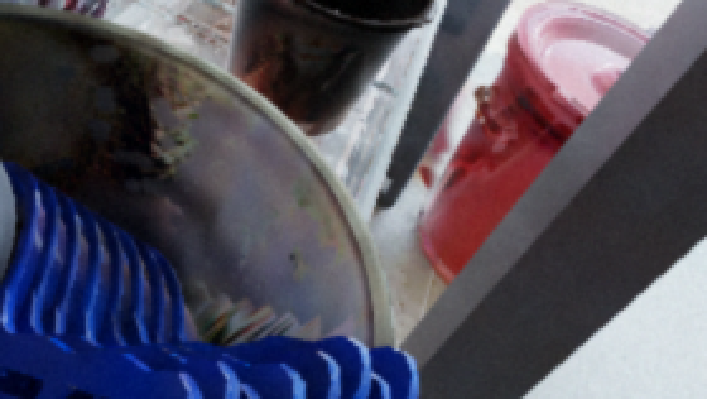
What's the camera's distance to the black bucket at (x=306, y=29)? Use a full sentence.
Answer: The distance from the camera to the black bucket at (x=306, y=29) is 0.781 metres.
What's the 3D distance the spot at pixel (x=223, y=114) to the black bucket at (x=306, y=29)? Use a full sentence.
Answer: As the crow flies, the spot at pixel (x=223, y=114) to the black bucket at (x=306, y=29) is 0.487 metres.
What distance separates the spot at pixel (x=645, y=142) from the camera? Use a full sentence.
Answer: The depth of the spot at pixel (x=645, y=142) is 0.766 metres.
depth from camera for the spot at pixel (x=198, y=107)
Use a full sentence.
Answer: The estimated depth of the spot at pixel (x=198, y=107) from the camera is 0.321 metres.
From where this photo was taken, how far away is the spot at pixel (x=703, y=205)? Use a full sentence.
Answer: The spot at pixel (x=703, y=205) has a depth from the camera of 0.798 metres.
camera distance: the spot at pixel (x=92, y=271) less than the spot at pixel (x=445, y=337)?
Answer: yes
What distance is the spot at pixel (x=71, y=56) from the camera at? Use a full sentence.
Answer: From the viewpoint of this photo, the spot at pixel (x=71, y=56) is 0.310 metres away.
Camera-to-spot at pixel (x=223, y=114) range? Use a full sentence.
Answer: The distance between the lens and the spot at pixel (x=223, y=114) is 0.319 metres.
